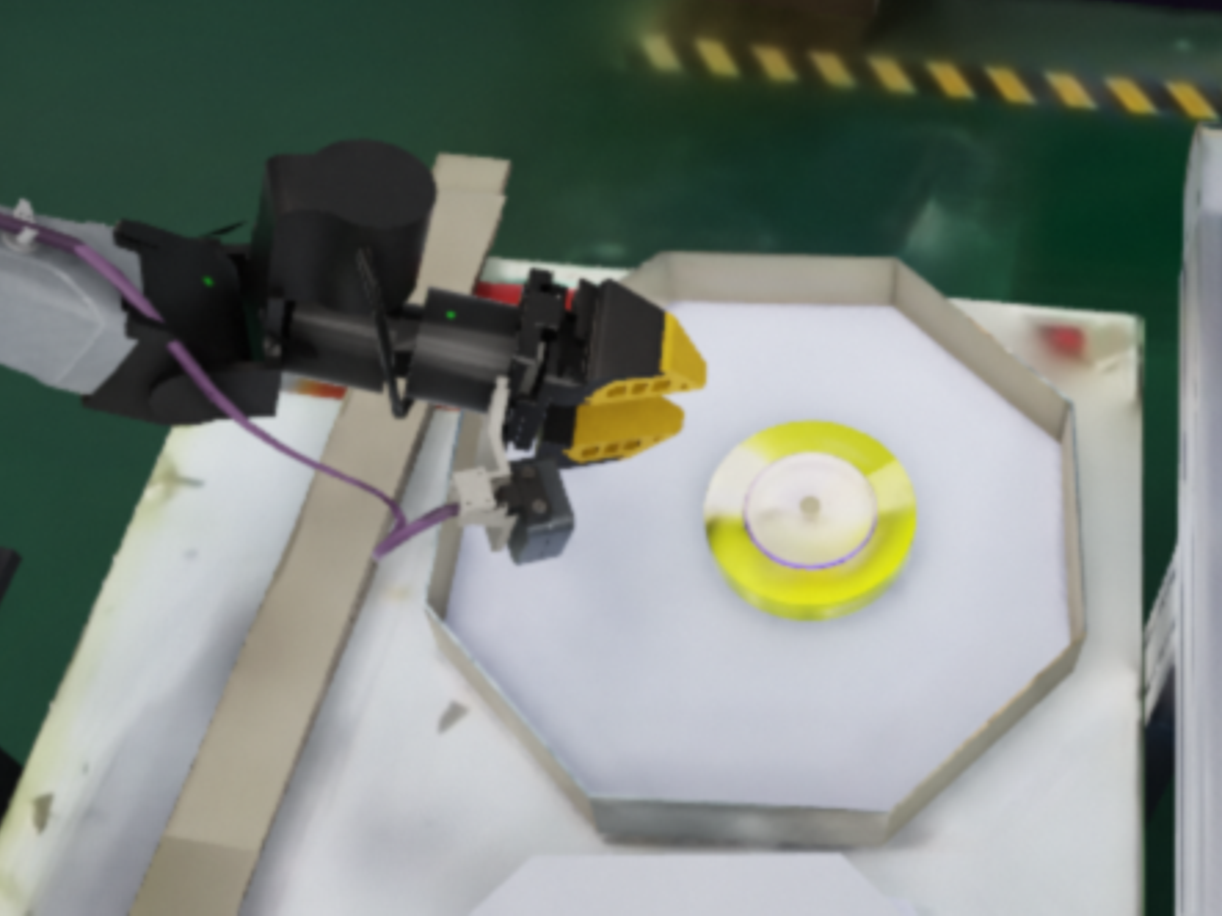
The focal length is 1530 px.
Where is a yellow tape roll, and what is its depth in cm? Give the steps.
Position in the image: (765, 520)
Edges: (704, 520), (915, 520)
Size in the image = 915 − 704 = 211 px
Actual size ≈ 12.2 cm
Distance = focal length × actual size / size in the image = 1530 × 12.2 / 211 = 88.5 cm
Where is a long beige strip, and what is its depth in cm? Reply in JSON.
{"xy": [307, 594], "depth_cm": 86.1}
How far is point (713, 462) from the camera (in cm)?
94.0
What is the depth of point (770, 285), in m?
0.996
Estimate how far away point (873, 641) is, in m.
0.871
